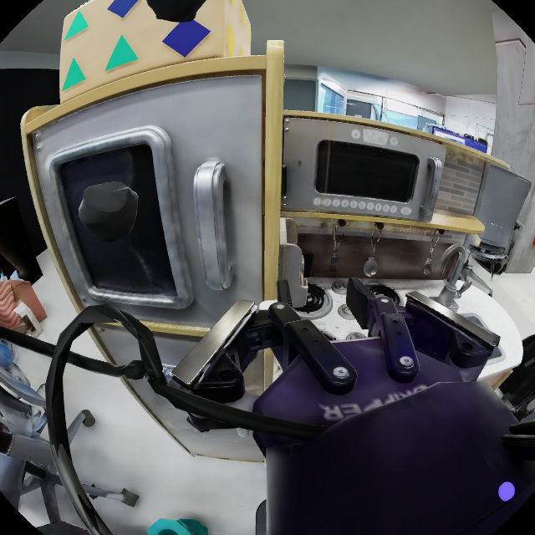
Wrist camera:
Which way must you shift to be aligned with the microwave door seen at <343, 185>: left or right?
right

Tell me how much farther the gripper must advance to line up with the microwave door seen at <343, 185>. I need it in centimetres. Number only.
26.2

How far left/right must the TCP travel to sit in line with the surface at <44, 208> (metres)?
0.295 to the left

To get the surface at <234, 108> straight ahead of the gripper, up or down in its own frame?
up

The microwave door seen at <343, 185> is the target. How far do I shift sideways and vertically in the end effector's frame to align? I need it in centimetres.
10.1 to the right and 7.5 up

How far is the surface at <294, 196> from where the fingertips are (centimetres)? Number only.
26.9

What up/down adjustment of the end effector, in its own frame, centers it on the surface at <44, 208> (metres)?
0.073 up

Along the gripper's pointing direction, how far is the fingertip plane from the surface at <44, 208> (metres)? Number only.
0.047

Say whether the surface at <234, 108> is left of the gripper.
yes

